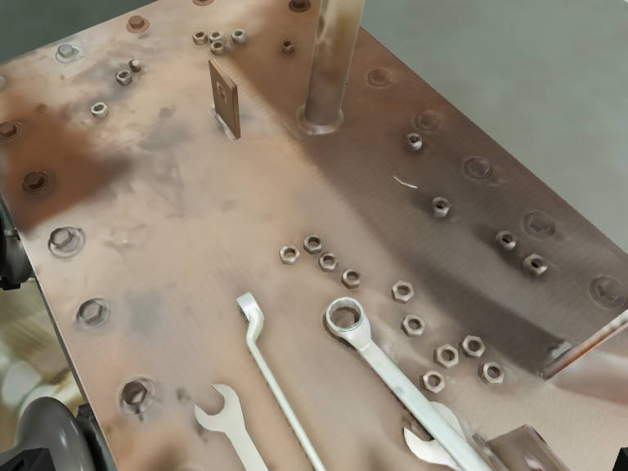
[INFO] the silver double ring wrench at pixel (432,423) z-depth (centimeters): 29
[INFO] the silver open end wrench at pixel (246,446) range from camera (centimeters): 29
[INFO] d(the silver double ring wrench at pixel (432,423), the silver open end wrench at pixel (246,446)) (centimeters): 12
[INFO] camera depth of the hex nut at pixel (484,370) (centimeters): 31
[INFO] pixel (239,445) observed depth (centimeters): 30
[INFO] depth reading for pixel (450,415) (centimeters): 30
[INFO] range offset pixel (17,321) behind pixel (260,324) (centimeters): 50
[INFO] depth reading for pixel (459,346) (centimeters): 33
